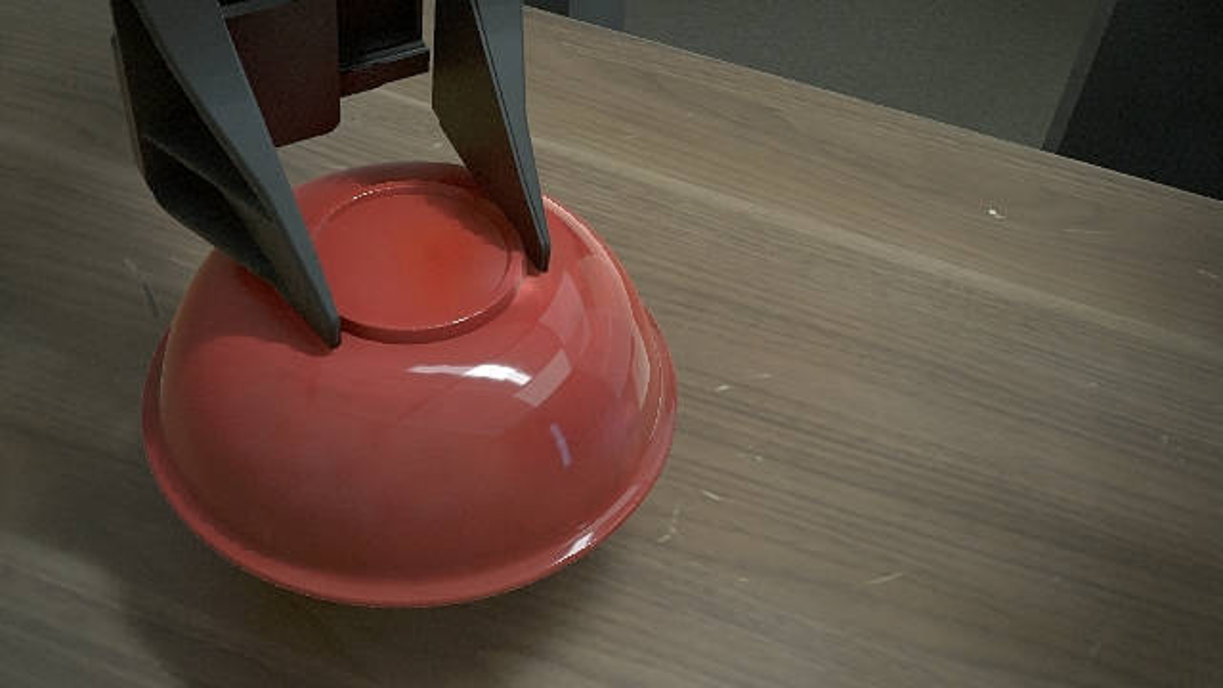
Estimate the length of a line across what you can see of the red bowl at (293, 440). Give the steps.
Actual size ≈ 14.1 cm
Edge pixels: (210, 548), (604, 242)
Size in pixels = √((604 - 210)² + (548 - 242)²) = 499 px
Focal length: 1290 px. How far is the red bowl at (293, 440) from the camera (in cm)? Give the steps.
Distance = focal length · actual size / size in pixels = 1290 · 14.1 / 499 = 36.5 cm
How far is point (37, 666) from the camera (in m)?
0.38
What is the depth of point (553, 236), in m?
0.38
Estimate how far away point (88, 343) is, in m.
0.47
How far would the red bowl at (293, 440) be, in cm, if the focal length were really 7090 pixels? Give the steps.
Distance = focal length · actual size / size in pixels = 7090 · 14.1 / 499 = 200.3 cm
